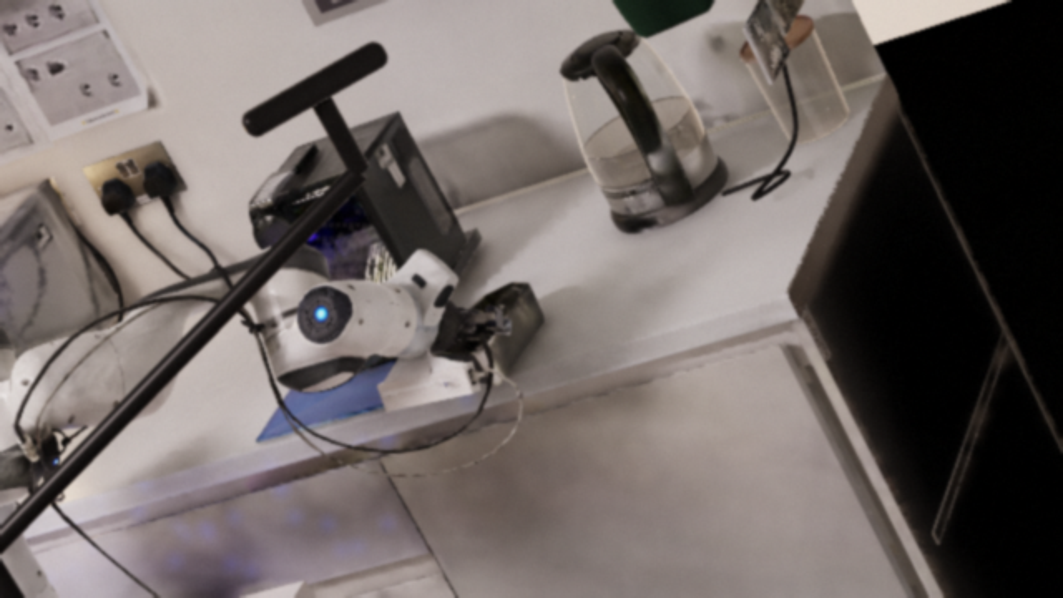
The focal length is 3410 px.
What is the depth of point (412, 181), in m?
4.55
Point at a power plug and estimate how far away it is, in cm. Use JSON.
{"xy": [120, 201], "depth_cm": 497.1}
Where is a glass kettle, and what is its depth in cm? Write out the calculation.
Pixel: (640, 170)
Edges: (592, 38), (682, 219)
Span in pixels = √((682 − 592)² + (219 − 38)²) = 202 px
Actual span ≈ 26.2 cm
Distance from the camera = focal length × actual span / span in pixels = 3410 × 26.2 / 202 = 442.3 cm
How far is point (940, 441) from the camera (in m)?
4.36
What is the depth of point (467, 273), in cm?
461.3
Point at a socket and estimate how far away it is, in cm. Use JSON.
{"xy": [103, 171], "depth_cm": 498.3}
